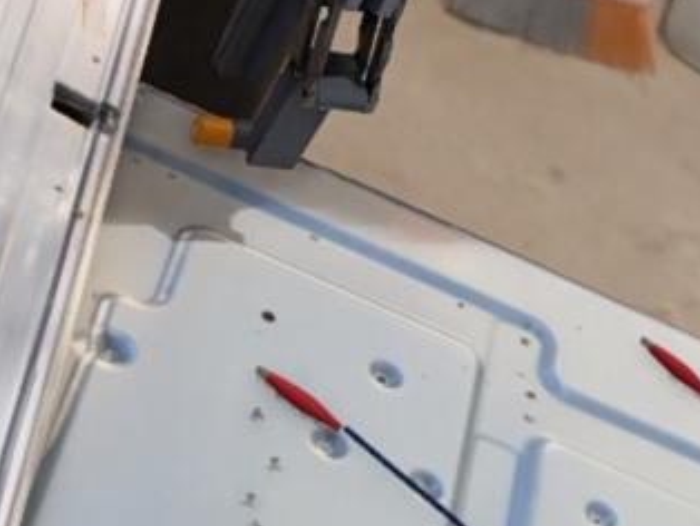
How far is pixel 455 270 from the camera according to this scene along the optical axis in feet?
3.972

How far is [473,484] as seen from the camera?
1123 mm

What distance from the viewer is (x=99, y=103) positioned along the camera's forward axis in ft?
3.863

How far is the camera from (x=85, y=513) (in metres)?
1.019

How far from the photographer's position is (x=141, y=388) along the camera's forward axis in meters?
1.076

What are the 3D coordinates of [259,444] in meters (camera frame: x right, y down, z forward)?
(-0.037, 0.075, 1.082)

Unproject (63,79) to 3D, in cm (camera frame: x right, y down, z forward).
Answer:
(-12.8, -8.2, 117.4)

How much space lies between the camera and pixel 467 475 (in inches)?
44.28

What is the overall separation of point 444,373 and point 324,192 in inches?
4.32

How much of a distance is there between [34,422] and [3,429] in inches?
0.56

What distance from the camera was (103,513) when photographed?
1.022 m

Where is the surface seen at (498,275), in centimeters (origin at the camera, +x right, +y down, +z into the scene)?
(6.9, 0.6, 122.1)

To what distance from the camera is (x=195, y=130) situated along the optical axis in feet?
3.907

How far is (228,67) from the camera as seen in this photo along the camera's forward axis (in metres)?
1.204

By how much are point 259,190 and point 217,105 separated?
39.7cm
